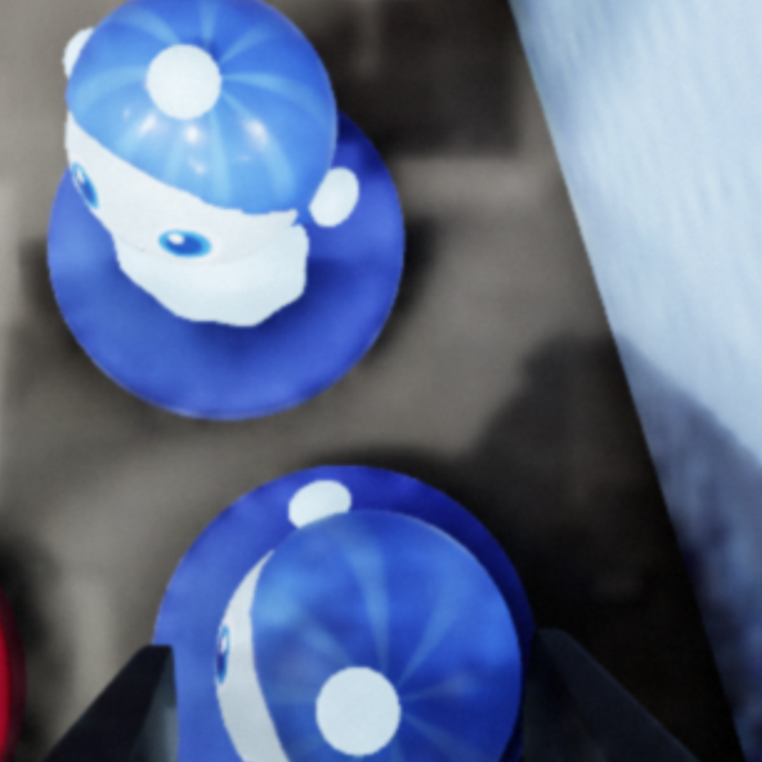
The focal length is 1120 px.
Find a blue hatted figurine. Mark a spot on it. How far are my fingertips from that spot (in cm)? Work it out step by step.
Where the fingertips would meet: at (350, 687), depth ≈ 11.2 cm
Blue hatted figurine: at (245, 280), depth ≈ 12.8 cm
Ahead = object depth - fingertip depth = 12.8 - 11.2 = 1.6 cm
Right of the fingertips ≈ -1.2 cm
Down from the fingertips ≈ -4.1 cm
Straight-line distance = √(ahead² + right² + down²) = √(1.6² + (-1.2)² + (-4.1)²) = 4.6 cm
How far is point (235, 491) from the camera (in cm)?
13.9
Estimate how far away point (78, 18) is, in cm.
15.4
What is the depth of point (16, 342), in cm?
14.3
